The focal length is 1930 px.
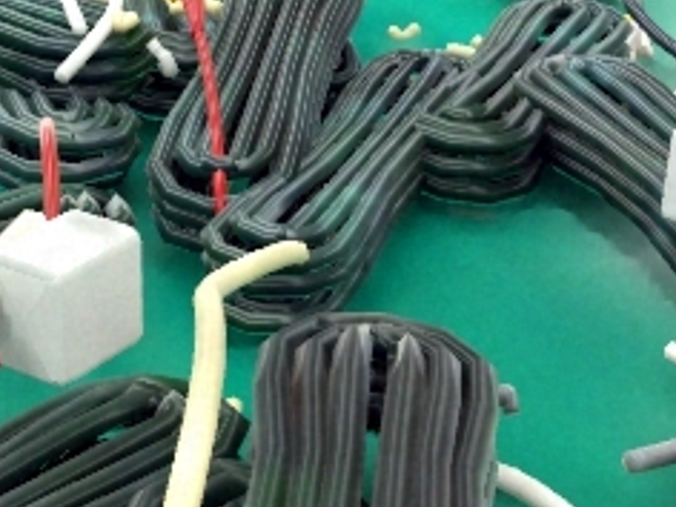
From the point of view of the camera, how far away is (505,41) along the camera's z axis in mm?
469

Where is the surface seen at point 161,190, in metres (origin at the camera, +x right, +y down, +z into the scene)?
(-0.035, -0.012, 0.379)

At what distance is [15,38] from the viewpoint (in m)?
0.414

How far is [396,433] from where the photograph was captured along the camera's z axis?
0.265 m

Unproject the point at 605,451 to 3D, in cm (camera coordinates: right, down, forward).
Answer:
(4.4, 3.3, 32.7)

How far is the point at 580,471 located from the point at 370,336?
0.149 ft

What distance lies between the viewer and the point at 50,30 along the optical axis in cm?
41.4

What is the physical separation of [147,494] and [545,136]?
181mm

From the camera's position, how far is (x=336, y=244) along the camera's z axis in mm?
353

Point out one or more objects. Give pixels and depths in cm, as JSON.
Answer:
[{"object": "hank", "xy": [236, 78], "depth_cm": 40.5}]

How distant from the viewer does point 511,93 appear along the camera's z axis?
0.434 m

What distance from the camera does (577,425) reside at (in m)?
0.334

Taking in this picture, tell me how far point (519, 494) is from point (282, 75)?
0.131 m

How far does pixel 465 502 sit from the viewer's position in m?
0.253
